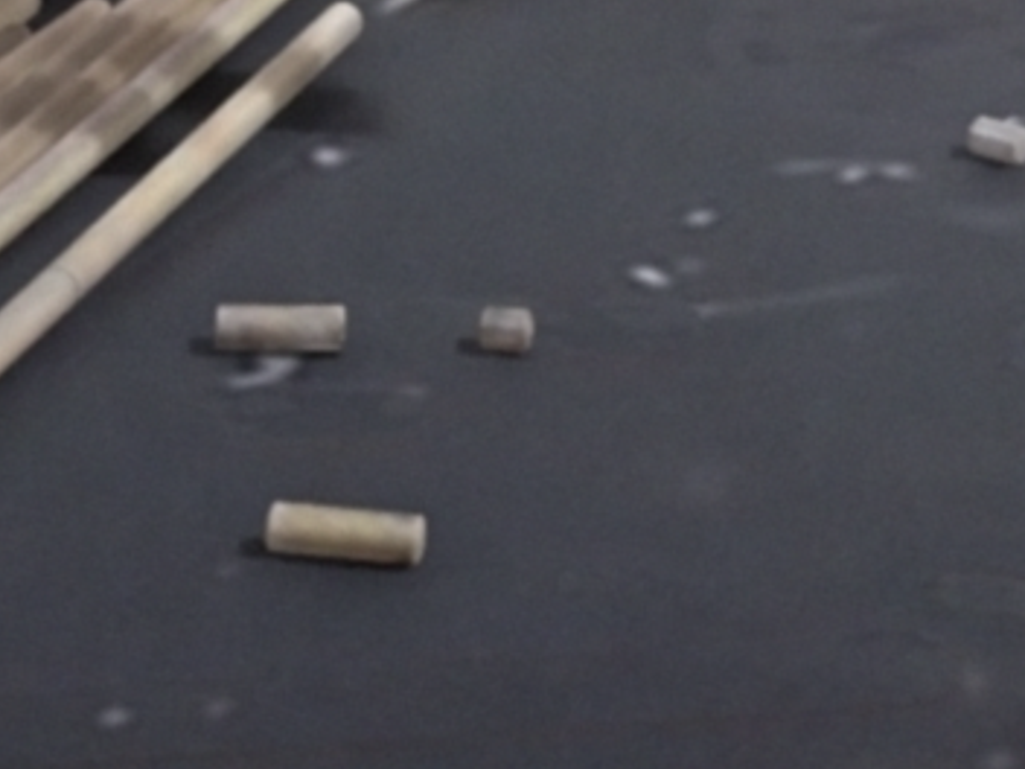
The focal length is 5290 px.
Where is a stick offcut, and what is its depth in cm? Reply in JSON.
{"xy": [318, 528], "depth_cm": 51.5}
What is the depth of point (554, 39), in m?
0.66
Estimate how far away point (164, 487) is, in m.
0.53
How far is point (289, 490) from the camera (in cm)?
53.1
